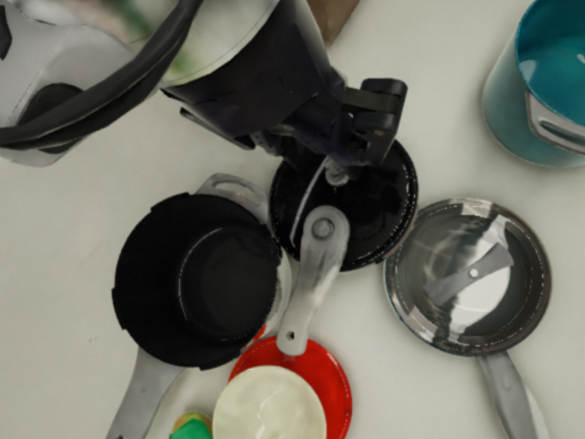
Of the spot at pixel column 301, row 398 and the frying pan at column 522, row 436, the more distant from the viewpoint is the spot at pixel column 301, row 398.
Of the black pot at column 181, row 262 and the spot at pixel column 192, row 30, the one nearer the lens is the spot at pixel column 192, row 30.
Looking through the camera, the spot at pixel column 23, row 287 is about 0.381 m away.
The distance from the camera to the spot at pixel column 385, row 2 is 0.377 m.
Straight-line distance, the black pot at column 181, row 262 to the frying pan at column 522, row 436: 0.284 m.
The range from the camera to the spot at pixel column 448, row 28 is 0.363 m.
